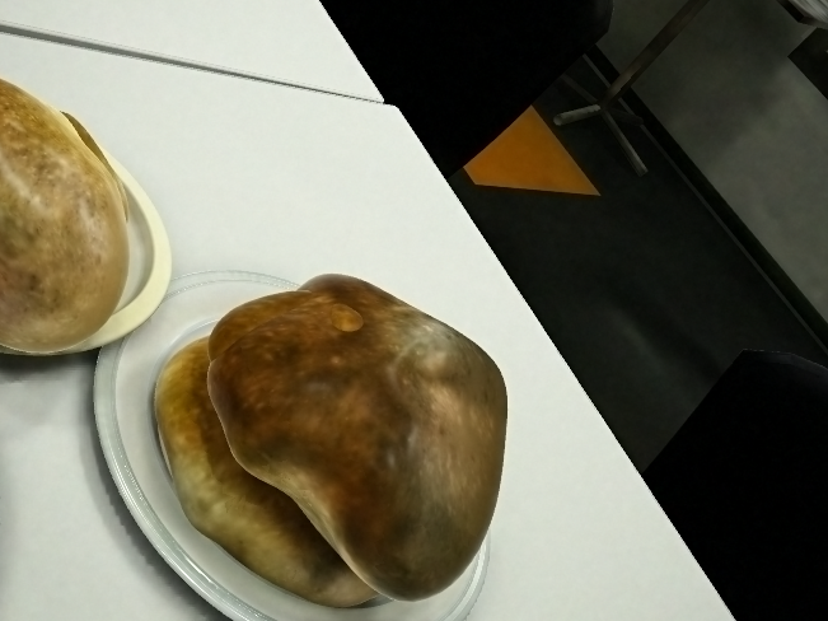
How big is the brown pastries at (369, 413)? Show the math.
Physical size ≈ 12.1 cm
Opposite edges: (250, 301), (488, 526)
Size in pixels = √((488 - 250)² + (526 - 301)²) = 328 px
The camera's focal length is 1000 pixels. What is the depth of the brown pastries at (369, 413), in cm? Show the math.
Distance = focal length · physical size / size in pixels = 1000 · 12.1 / 328 = 36.9 cm
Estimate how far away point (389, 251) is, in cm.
58.6
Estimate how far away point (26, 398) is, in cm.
36.5
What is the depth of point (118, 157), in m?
0.493
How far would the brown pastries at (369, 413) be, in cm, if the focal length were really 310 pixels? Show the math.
Distance = focal length · physical size / size in pixels = 310 · 12.1 / 328 = 11.4 cm
